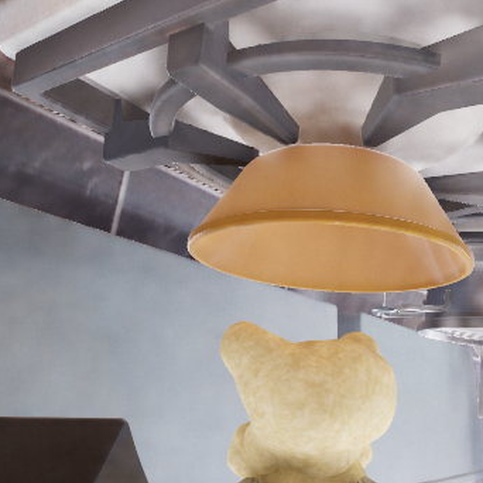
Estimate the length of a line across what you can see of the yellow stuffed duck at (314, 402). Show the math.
Physical size ~ 4.0 cm
Edges: (242, 402), (396, 402)
Size in the image = 396 - 242 = 154 px
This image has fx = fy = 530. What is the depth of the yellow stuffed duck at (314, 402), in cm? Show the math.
Depth = focal length * physical size / size in the image = 530 * 4.0 / 154 = 13.8 cm
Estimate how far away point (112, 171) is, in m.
0.233
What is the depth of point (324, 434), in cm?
12.6
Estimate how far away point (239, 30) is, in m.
0.128
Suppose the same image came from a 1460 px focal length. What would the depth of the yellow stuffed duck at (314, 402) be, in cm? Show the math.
Depth = focal length * physical size / size in the image = 1460 * 4.0 / 154 = 37.9 cm
